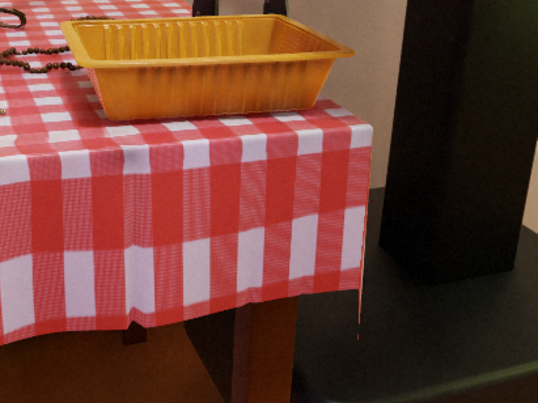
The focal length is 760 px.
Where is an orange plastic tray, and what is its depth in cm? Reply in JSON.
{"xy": [210, 75], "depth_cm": 68.6}
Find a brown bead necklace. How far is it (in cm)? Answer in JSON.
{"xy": [50, 67], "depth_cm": 85.4}
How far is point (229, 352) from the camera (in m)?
1.215
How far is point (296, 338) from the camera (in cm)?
107.1
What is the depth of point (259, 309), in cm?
77.0
